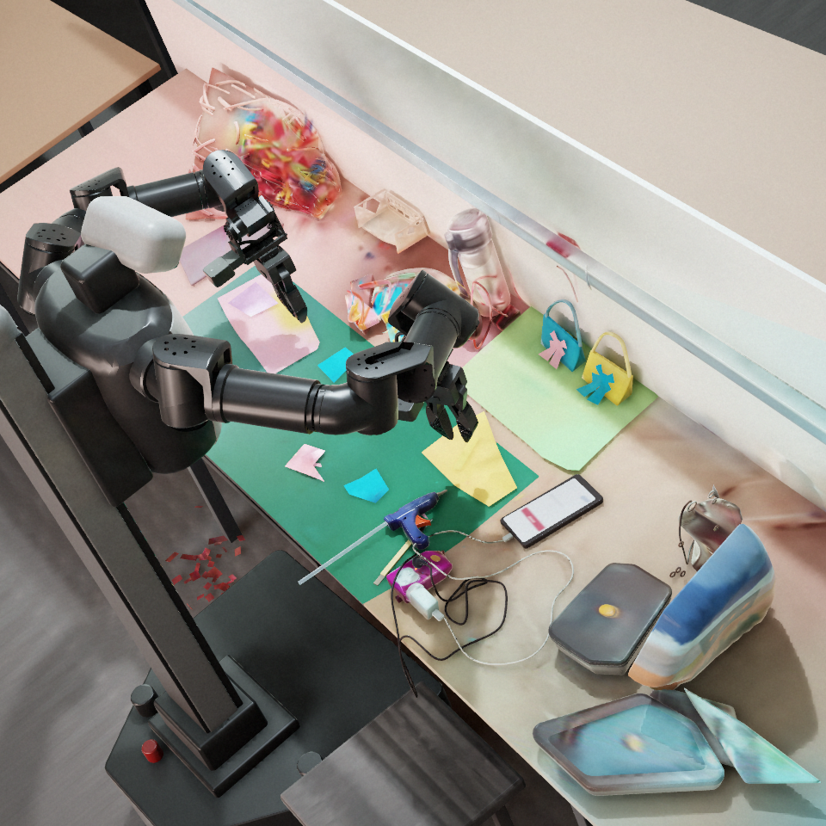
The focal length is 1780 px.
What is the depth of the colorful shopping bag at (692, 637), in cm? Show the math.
Actual span: about 27.1 cm
Endpoints: (649, 687), (767, 553)
Span in pixels = sqrt((767 - 649)^2 + (687 - 553)^2) = 179 px
Depth = focal length * actual span / span in pixels = 1780 * 27.1 / 179 = 269.5 cm
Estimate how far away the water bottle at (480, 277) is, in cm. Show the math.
Actual span: about 9.1 cm
Endpoints: (457, 285), (502, 271)
Span in pixels = sqrt((502 - 457)^2 + (285 - 271)^2) = 47 px
Depth = focal length * actual span / span in pixels = 1780 * 9.1 / 47 = 344.6 cm
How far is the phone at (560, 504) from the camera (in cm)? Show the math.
Actual span: about 16.6 cm
Endpoints: (511, 534), (591, 486)
Span in pixels = sqrt((591 - 511)^2 + (534 - 486)^2) = 93 px
Depth = focal length * actual span / span in pixels = 1780 * 16.6 / 93 = 317.7 cm
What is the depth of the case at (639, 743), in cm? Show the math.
Actual span: about 25.4 cm
Endpoints: (541, 748), (706, 740)
Span in pixels = sqrt((706 - 541)^2 + (748 - 740)^2) = 165 px
Depth = focal length * actual span / span in pixels = 1780 * 25.4 / 165 = 274.0 cm
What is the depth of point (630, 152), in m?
3.73
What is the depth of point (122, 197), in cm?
291.2
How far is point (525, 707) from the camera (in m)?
2.88
